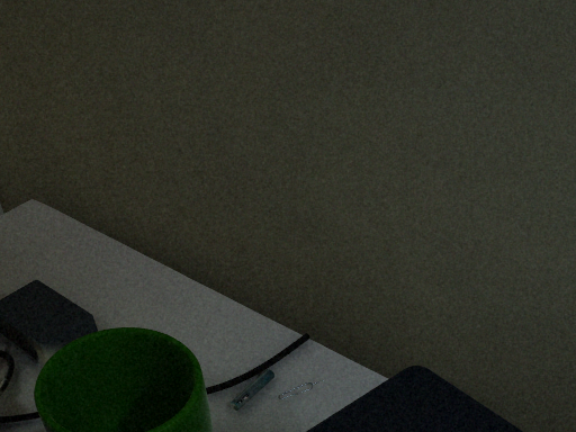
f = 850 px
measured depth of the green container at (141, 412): 48.7 cm.
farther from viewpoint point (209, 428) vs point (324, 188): Point (324, 188).
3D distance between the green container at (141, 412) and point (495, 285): 21.7 cm.
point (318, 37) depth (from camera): 48.5 cm.
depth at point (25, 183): 80.5 cm.
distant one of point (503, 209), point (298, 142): Point (298, 142).
